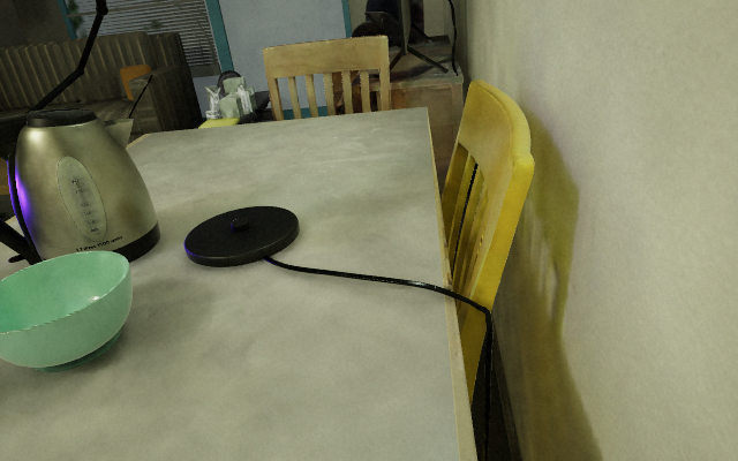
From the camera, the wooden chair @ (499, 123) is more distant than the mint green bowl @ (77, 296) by 3.6 inches.
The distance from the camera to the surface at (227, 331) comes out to 21.1 inches.
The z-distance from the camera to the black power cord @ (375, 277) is 22.2 inches.
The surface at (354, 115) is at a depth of 51.0 inches.
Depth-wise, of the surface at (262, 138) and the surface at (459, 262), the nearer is the surface at (459, 262).
